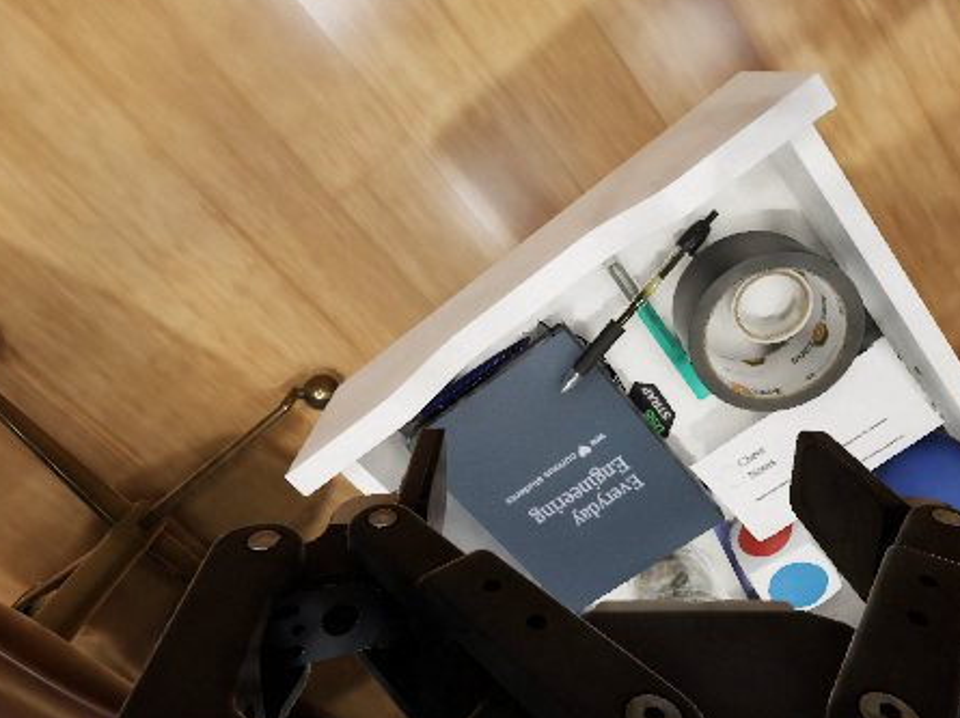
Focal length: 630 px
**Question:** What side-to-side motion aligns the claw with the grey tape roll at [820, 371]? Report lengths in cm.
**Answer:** 15 centimeters right

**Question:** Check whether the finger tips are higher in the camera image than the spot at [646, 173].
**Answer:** no

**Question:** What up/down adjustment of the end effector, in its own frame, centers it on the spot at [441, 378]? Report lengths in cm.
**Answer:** 4 centimeters down

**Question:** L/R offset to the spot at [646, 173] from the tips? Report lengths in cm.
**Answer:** 4 centimeters right

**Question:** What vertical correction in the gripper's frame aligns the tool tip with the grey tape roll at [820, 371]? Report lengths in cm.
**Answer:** 5 centimeters down

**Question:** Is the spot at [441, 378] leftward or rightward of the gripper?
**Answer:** left

